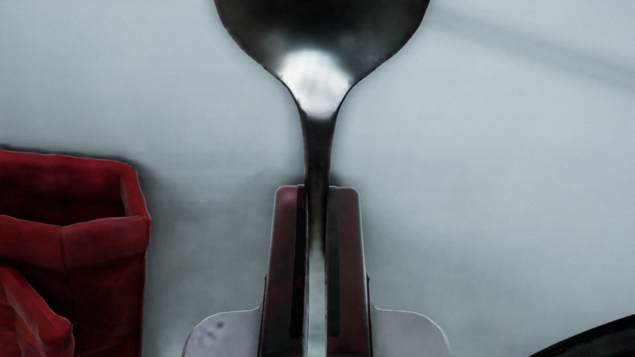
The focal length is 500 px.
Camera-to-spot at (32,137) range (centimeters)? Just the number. 10.1
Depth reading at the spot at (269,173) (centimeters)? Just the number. 10.8
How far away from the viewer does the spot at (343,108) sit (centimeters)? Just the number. 9.6
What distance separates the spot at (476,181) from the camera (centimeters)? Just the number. 10.9
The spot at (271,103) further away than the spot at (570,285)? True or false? False
